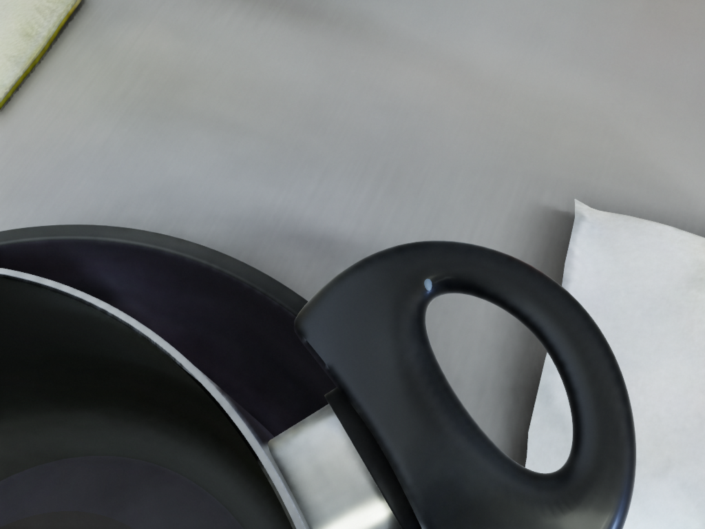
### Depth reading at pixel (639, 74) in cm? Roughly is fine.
Approximately 29 cm.

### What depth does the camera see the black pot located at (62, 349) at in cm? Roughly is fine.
Approximately 21 cm.

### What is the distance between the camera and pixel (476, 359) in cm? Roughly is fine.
Approximately 24 cm.

